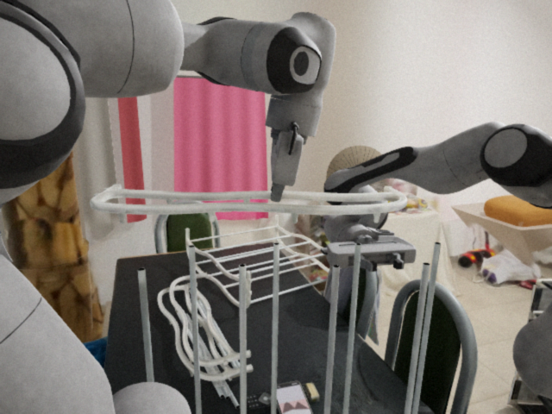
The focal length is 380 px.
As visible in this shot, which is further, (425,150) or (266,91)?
(425,150)

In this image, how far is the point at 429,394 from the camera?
3.288 ft

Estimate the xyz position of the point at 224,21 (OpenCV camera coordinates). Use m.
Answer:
(-0.075, -0.270, 0.558)

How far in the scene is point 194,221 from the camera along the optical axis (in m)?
1.885

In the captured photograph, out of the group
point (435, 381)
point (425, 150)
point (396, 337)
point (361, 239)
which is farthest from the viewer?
point (396, 337)

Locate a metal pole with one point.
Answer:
(193, 287)

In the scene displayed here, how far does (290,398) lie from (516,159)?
67.7 centimetres

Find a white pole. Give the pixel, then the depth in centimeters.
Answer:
(241, 360), 56.1 centimeters

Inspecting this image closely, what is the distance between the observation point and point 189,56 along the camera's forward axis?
20.61 inches

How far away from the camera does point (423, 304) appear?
1.818 feet

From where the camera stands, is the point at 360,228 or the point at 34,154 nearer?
the point at 34,154

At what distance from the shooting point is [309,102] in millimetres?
599

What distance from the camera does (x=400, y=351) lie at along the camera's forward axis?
3.739 feet

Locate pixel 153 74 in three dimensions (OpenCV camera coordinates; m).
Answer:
(-0.115, -0.124, 0.357)

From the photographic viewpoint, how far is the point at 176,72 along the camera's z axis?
388 millimetres

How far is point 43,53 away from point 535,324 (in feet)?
2.051

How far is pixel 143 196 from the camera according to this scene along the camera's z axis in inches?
25.85

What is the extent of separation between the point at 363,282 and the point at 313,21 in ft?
2.892

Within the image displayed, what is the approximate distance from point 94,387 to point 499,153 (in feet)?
2.092
